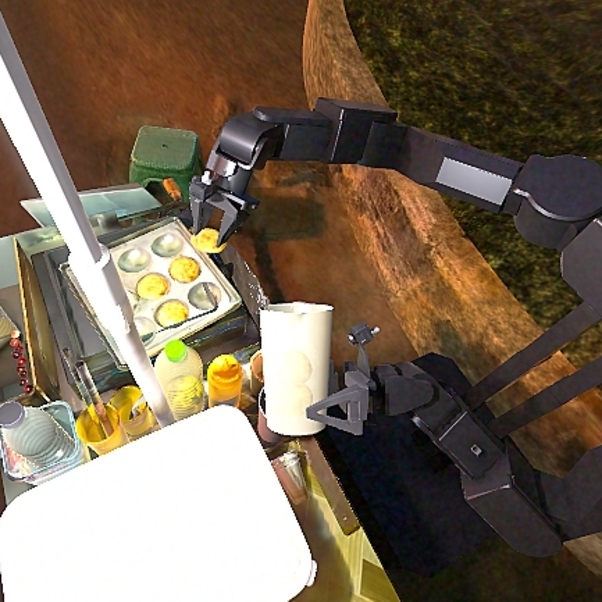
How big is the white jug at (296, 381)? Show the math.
Physical size ~ 20.0 cm
Endpoints: (296, 301), (296, 434)
Apparent size = 434 - 301 = 133 px
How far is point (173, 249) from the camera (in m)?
0.913
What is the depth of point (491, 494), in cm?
67.7
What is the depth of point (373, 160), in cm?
87.0
